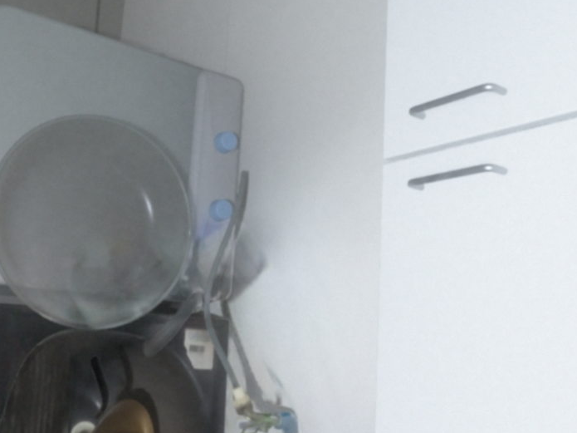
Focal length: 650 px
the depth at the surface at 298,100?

1.41 m

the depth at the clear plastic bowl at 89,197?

1.32 m

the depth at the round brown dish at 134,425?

1.39 m

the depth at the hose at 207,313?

1.25 m

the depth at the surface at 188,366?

1.41 m

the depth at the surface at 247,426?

1.18 m

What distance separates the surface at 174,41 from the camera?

1.96 m

